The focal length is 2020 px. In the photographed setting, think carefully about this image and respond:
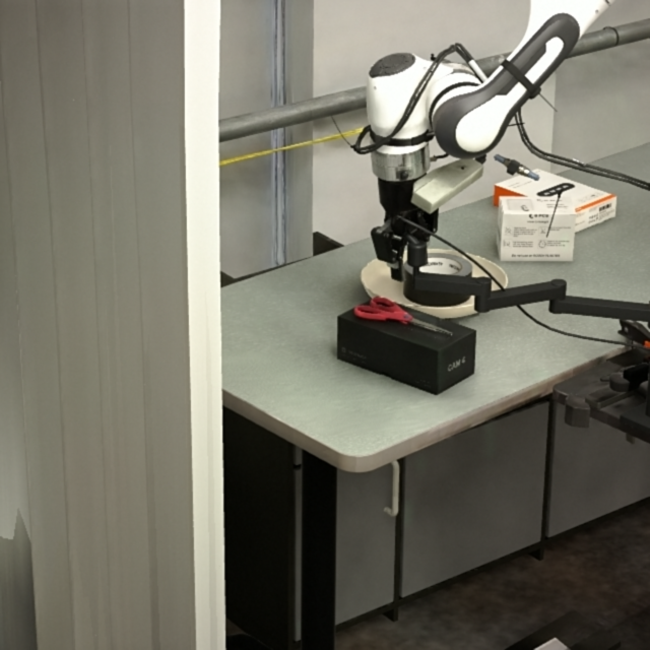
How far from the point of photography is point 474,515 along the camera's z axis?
3936 mm

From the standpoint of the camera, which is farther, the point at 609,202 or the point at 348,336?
the point at 609,202

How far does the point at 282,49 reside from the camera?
3940 millimetres

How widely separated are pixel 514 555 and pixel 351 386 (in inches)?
40.97

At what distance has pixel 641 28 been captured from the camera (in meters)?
4.293

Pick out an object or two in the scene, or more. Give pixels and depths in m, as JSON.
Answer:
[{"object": "red scissors", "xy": [392, 310], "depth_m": 3.198}, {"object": "white box", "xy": [536, 212], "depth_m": 3.565}]

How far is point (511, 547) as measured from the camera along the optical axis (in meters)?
4.038

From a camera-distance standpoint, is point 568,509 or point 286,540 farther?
point 568,509

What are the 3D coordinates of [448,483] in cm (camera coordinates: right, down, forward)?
(23.5, 30.3, 385.8)

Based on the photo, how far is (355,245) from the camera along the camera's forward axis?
144.09 inches

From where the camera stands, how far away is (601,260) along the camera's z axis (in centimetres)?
360.5

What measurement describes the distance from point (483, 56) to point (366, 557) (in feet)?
3.548

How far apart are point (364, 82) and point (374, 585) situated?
983 mm

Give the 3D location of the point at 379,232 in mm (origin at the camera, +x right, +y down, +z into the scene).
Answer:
(82, -140, 3045)

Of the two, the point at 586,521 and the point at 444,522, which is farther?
the point at 586,521

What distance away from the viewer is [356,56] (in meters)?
3.951

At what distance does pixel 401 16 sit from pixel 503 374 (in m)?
1.059

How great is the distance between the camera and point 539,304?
343.2 centimetres
